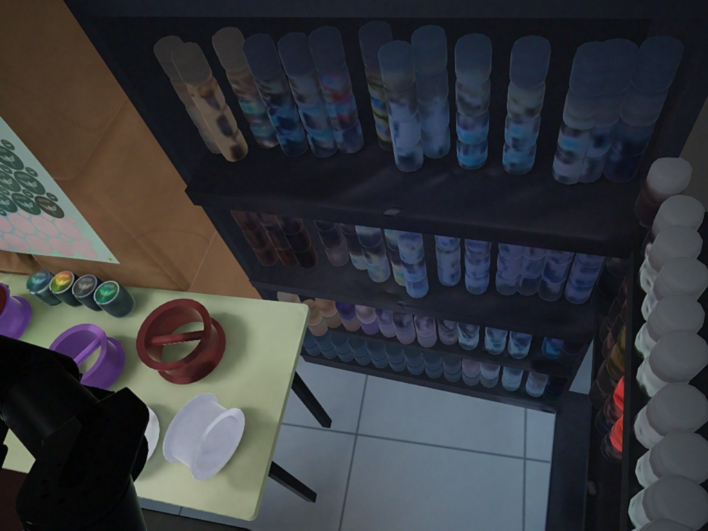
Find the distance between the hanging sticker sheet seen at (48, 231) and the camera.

About 36.4 inches from the camera.

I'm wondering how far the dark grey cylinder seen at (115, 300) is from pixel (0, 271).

Somewhere around 14.4 inches.

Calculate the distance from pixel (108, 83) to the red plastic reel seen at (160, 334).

It comes to 18.5 inches.

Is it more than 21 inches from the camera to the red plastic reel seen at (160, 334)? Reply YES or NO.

YES

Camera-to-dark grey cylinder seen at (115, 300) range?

I'd say 42.1 inches.

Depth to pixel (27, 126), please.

It's about 30.0 inches away.

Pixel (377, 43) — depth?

The camera is 31.6 inches from pixel (377, 43).

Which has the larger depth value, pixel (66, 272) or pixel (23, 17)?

Pixel (66, 272) is the more distant one.

